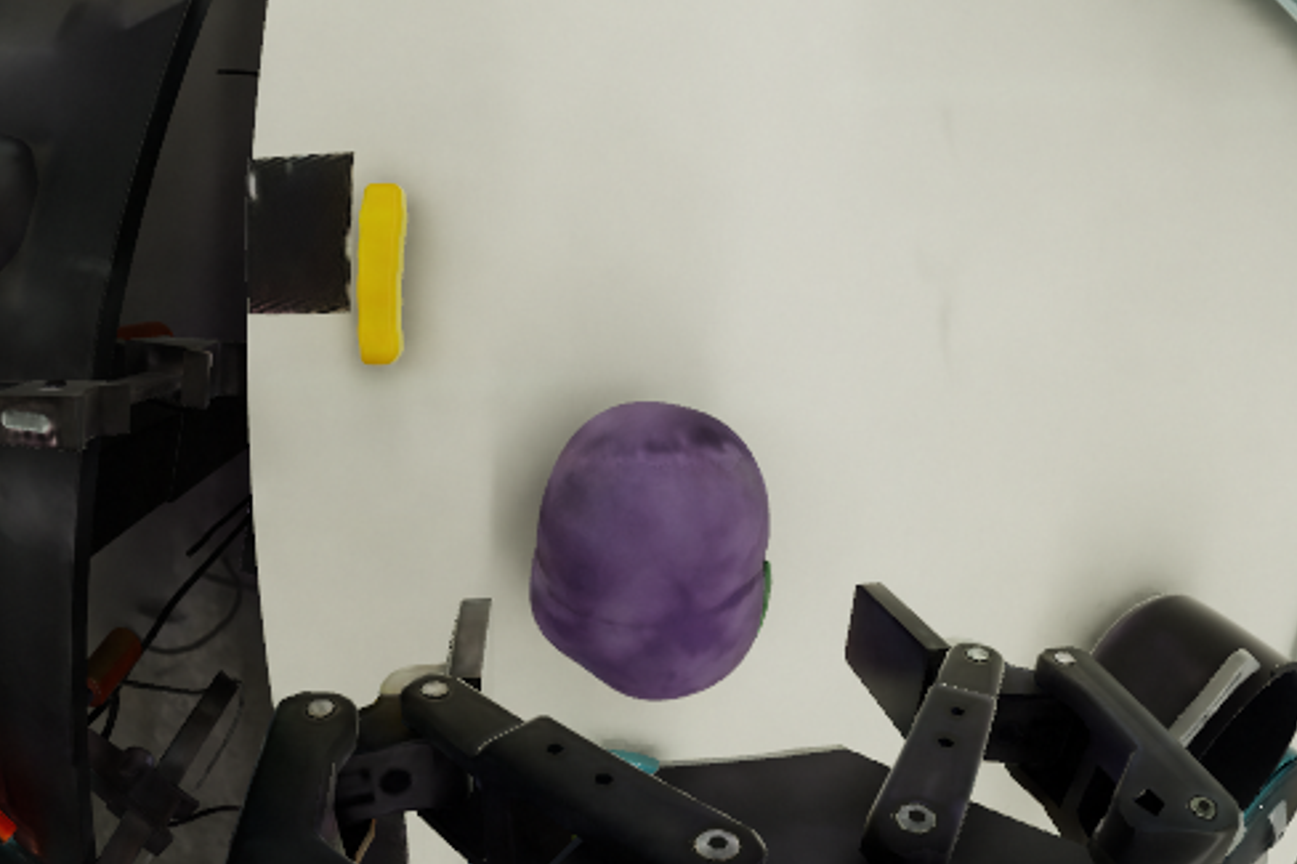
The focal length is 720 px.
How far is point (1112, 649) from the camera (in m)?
0.238
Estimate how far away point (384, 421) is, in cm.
22.1
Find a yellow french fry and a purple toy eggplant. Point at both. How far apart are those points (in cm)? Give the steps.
Yellow french fry: pixel (386, 323), depth ≈ 20.0 cm
Purple toy eggplant: pixel (660, 495), depth ≈ 16.5 cm
Offset across the image ≈ 8.8 cm
Depth offset = 20.0 − 16.5 = 3.5 cm
Straight-line distance = √(offset across the image² + depth offset²) = √(8.8² + 3.5²) = 9.5 cm
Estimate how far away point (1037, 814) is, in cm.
28.7
